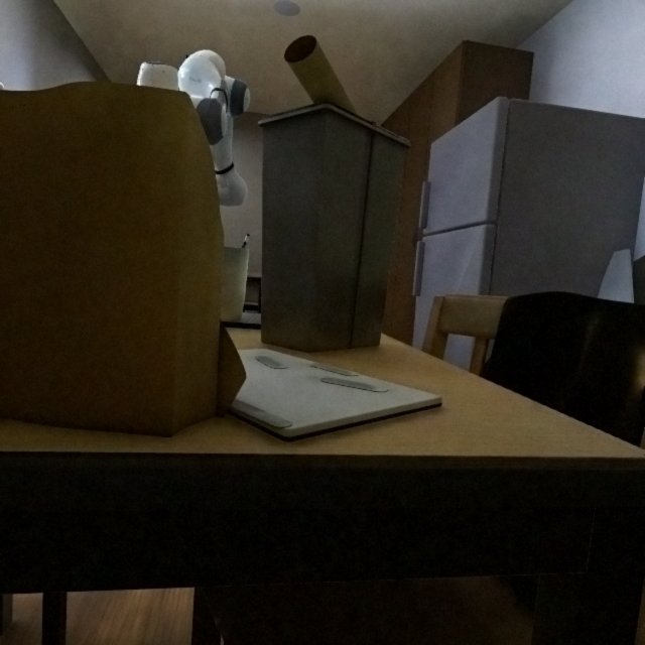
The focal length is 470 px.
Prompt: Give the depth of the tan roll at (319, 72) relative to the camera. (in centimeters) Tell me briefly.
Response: 62.1 cm.

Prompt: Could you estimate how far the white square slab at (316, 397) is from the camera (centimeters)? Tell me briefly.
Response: 41.1 cm, roughly.

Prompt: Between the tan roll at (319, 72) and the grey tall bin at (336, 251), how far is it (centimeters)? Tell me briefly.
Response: Straight line: 24.4 cm.

